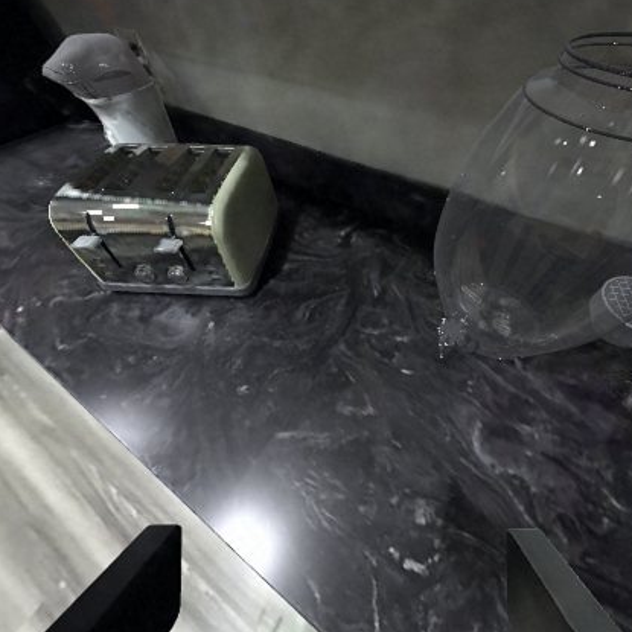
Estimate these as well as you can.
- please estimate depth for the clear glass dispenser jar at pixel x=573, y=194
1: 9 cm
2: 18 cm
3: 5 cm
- 2
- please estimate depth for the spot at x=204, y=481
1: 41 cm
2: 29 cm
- 1
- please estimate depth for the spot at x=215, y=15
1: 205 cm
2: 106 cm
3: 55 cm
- 3
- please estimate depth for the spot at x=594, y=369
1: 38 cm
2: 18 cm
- 1
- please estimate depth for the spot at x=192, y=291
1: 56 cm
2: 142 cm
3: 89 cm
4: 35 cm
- 1
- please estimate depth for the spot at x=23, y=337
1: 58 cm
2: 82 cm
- 1
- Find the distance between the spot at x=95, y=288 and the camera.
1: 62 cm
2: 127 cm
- 1
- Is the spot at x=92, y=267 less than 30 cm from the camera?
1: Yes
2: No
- 2
